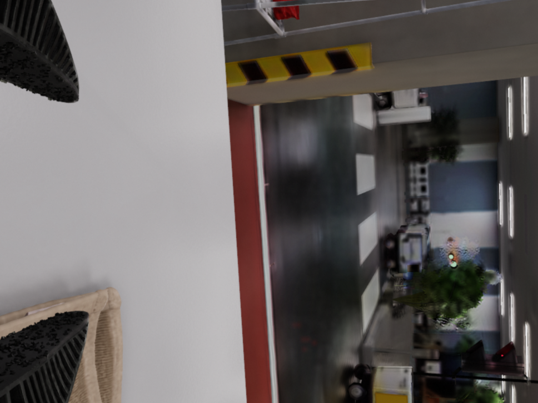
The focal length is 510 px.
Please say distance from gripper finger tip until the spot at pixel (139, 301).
25.7 cm
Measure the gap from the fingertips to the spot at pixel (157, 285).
27.7 cm
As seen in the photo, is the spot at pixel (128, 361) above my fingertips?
no
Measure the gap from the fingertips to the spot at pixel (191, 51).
38.3 cm
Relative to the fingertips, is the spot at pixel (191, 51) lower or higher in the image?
higher
